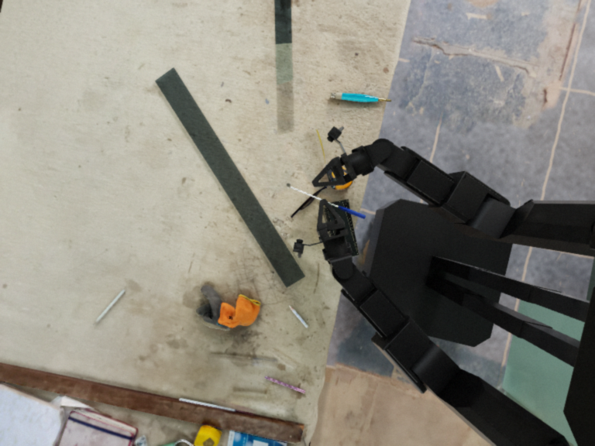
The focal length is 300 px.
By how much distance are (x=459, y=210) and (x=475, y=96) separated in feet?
4.229

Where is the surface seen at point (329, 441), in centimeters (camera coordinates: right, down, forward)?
(18.0, 122.5, 170.5)

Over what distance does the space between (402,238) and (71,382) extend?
135.3 cm

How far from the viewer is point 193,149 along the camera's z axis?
2.993 ft

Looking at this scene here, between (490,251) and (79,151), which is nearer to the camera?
(79,151)

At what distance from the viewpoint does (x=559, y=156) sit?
5.386 feet

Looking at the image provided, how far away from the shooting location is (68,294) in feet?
3.069

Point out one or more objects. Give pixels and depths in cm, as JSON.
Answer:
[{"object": "long brown bar", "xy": [211, 414], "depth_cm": 89.6}, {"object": "long dark flat strip", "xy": [242, 195], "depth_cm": 90.0}]

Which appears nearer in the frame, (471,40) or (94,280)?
(94,280)

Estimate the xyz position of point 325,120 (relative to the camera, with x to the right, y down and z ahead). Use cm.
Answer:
(8.3, -30.0, 89.0)

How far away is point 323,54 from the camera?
2.919ft

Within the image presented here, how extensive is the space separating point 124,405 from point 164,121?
2.815 feet

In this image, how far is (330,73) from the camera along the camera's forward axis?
889 millimetres

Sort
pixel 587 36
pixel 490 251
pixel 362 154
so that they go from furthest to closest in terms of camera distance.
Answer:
pixel 587 36 → pixel 490 251 → pixel 362 154

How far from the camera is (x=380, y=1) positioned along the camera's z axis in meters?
0.880

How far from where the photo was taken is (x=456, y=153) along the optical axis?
167.2 centimetres

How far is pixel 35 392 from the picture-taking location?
3.092 feet

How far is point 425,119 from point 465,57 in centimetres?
39.6
